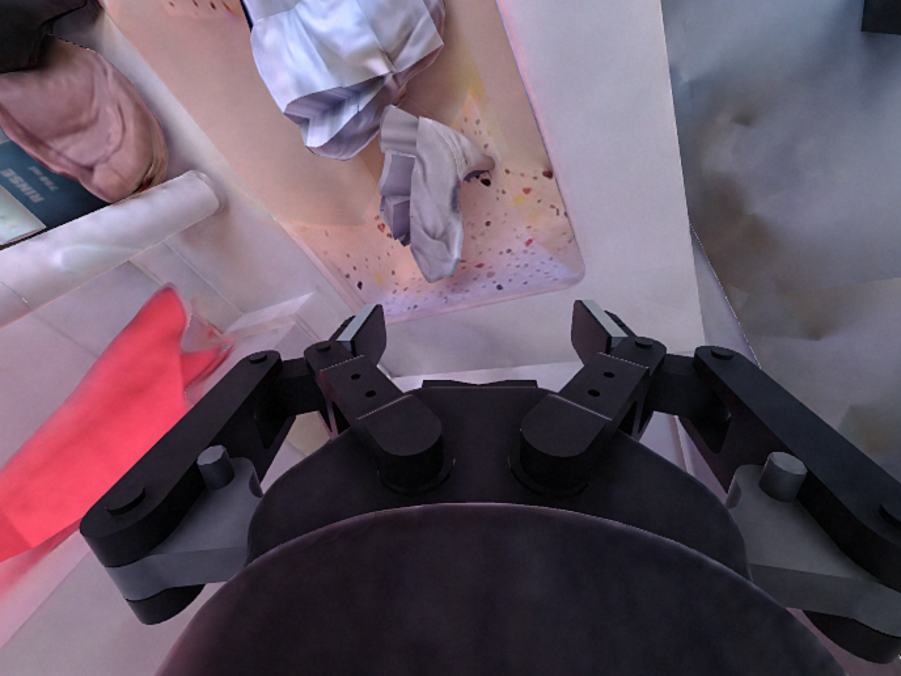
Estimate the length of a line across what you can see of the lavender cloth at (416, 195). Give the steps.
Actual span ≈ 12.8 cm
Edges: (400, 242), (443, 124)
Apparent span = √((443 − 400)² + (242 − 124)²) = 126 px
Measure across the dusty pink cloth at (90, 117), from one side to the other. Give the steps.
Actual span ≈ 11.6 cm
Edges: (33, 158), (134, 86)
Apparent span = √((134 − 33)² + (158 − 86)²) = 124 px
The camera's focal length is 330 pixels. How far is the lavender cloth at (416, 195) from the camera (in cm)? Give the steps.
Distance from the camera = focal length × actual span / apparent span = 330 × 12.8 / 126 = 33.5 cm
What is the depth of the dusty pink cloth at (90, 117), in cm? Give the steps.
Distance from the camera = focal length × actual span / apparent span = 330 × 11.6 / 124 = 30.9 cm
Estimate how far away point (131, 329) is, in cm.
34.7
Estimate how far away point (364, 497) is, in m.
0.06
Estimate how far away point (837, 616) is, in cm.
5.3
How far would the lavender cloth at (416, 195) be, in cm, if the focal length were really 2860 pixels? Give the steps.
Distance from the camera = focal length × actual span / apparent span = 2860 × 12.8 / 126 = 290.5 cm
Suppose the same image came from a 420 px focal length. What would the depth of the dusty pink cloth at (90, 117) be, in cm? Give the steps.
Distance from the camera = focal length × actual span / apparent span = 420 × 11.6 / 124 = 39.3 cm
